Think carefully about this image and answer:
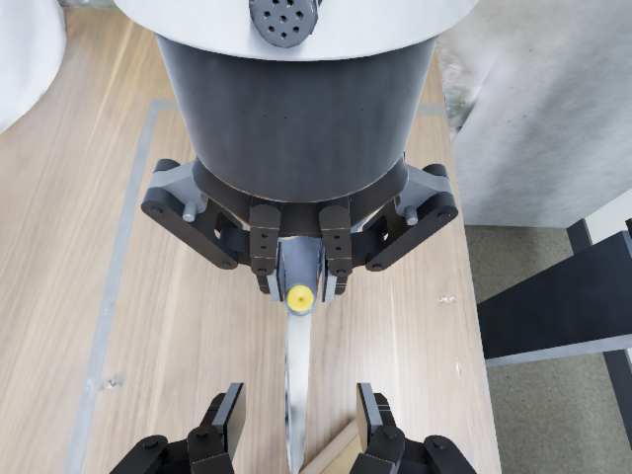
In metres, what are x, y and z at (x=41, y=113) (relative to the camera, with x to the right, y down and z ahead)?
(-0.441, -0.199, 0.582)

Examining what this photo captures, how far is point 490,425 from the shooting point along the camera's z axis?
41.8 centimetres

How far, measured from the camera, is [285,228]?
0.160 meters

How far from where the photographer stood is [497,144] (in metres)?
1.010

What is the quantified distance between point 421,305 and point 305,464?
23.1cm

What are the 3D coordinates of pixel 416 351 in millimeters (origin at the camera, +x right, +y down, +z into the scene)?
(124, 141, 449)

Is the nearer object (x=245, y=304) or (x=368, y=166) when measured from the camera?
(x=368, y=166)

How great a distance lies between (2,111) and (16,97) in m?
0.030

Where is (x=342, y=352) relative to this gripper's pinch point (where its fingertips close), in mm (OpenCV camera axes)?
(40, 57, 259)

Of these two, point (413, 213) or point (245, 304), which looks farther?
point (245, 304)

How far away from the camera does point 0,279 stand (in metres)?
0.474

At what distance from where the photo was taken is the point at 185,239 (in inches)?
6.52

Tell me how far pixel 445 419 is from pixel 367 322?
0.139 m

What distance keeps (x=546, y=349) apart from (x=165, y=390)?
2.195 ft

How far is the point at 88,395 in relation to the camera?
42.2cm

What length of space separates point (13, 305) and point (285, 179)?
535 millimetres

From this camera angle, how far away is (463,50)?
74.3 cm

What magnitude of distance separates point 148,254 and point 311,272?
0.344 metres

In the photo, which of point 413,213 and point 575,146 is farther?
point 575,146

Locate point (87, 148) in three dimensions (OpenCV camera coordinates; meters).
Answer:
(-0.352, -0.136, 0.557)

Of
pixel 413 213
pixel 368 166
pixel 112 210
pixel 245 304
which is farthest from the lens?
pixel 112 210

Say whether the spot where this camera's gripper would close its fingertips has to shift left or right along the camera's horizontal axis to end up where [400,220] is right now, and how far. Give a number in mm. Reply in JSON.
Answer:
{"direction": "right", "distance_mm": 47}

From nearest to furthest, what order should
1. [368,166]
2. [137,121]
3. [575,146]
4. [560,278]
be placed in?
[368,166]
[137,121]
[560,278]
[575,146]

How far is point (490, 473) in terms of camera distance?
0.399m

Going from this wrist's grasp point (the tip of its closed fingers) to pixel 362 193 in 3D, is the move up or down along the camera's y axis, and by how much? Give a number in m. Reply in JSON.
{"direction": "up", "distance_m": 0.102}

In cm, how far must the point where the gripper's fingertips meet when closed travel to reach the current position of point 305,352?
3.3

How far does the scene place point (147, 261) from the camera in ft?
1.600
